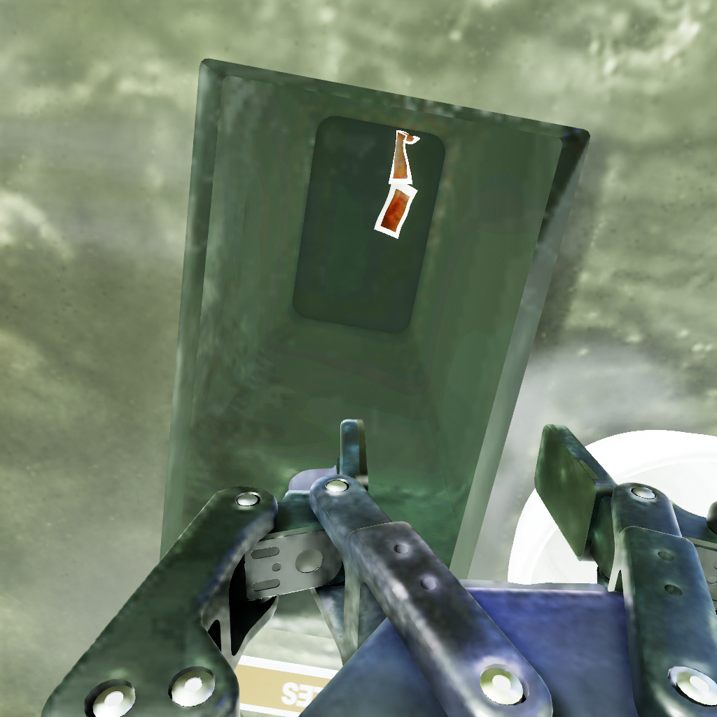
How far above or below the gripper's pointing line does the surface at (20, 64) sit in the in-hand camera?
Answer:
up: 11.7 cm
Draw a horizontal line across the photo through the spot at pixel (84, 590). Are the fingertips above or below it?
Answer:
above
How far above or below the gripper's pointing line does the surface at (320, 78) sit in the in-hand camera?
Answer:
up: 11.3 cm
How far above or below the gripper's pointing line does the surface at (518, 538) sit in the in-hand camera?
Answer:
down: 4.2 cm
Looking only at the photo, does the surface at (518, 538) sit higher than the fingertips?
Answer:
no
